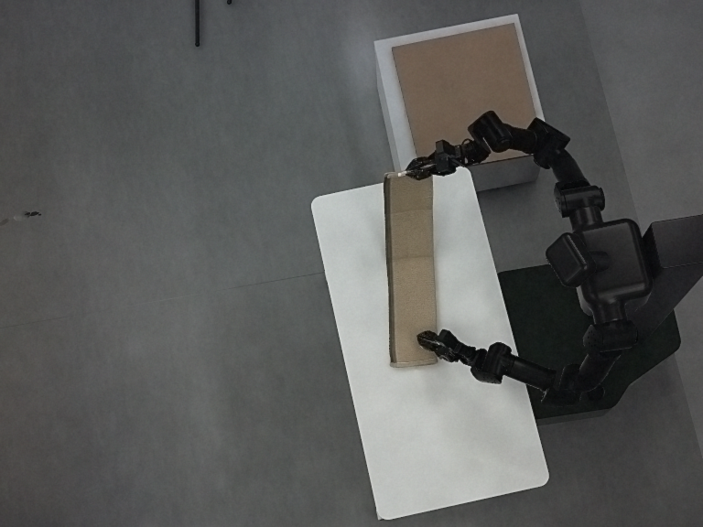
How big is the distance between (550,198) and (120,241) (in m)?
1.879

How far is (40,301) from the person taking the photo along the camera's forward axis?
519.2 centimetres

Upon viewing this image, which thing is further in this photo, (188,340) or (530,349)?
(188,340)

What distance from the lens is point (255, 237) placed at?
5227 millimetres

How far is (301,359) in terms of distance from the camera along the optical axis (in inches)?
199.49

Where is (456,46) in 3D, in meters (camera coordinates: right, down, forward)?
(0.429, -0.889, 4.924)

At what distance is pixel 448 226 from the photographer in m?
4.374

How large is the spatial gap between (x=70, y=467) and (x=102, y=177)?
1278 millimetres

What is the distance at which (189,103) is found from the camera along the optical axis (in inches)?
213.33

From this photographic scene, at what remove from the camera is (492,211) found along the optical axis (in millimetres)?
5209

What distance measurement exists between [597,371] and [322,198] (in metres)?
1.223

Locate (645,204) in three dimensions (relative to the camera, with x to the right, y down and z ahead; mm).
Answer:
(1267, -254, 5186)

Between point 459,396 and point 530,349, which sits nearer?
point 459,396

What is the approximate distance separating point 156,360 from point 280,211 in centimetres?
83.5

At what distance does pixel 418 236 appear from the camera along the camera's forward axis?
4.287 m

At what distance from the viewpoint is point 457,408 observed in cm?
418.1

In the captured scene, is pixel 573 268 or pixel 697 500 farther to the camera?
pixel 697 500
